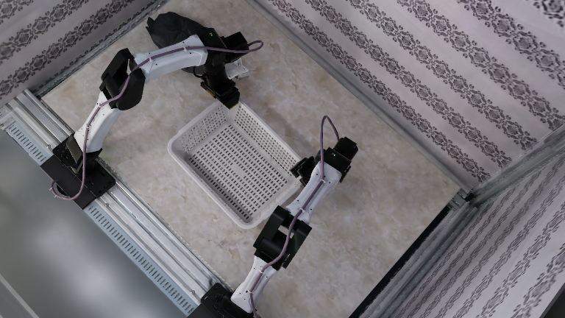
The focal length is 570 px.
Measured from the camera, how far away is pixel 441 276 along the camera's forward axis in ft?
4.81

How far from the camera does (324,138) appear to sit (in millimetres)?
1773

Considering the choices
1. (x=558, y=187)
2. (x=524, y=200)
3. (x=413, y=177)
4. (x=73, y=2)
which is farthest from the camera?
(x=413, y=177)

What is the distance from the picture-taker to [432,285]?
1475 millimetres

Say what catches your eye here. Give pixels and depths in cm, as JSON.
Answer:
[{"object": "white plastic basket", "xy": [185, 165], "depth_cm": 159.0}]

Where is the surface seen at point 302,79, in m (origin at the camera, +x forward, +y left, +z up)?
(1.839, -0.065, 0.256)

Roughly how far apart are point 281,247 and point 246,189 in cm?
45.7

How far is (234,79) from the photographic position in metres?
1.81

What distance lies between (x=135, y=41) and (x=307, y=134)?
624 mm

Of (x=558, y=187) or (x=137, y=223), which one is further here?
(x=137, y=223)

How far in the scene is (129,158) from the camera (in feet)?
5.54

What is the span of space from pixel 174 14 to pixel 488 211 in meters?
1.12

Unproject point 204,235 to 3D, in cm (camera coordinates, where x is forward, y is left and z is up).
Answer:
(163.2, 22.3, -21.6)

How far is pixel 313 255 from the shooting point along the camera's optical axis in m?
1.64

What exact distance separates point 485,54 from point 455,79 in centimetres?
14.8

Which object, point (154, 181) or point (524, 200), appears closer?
point (524, 200)

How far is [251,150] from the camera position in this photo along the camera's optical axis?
1.73 m

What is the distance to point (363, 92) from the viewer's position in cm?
185.9
